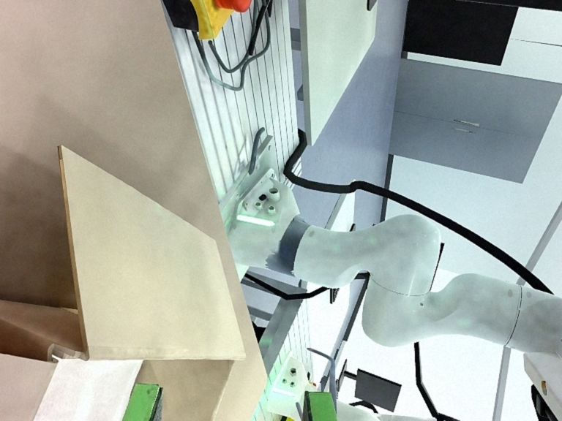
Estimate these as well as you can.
Is the separation between pixel x=200, y=222 and the camera under 28 cm?
(1) Yes
(2) No
2
Is the separation between pixel x=222, y=47 and the camera under 40 cm?
(1) No
(2) Yes
1
Is the separation between pixel x=244, y=41 and the camera under 41 cm?
(1) Yes
(2) No
2
Is the separation between pixel x=328, y=26 and the camera under 230 cm?
(1) No
(2) Yes
2
